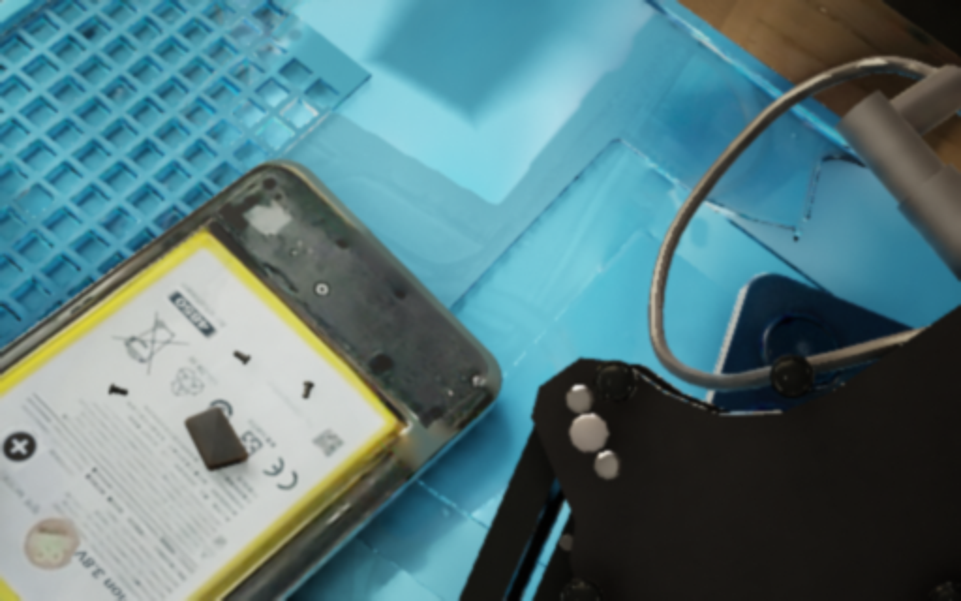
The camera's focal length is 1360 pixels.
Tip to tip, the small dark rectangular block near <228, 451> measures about 1.3 centimetres.
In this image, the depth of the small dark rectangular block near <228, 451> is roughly 27.3 centimetres.
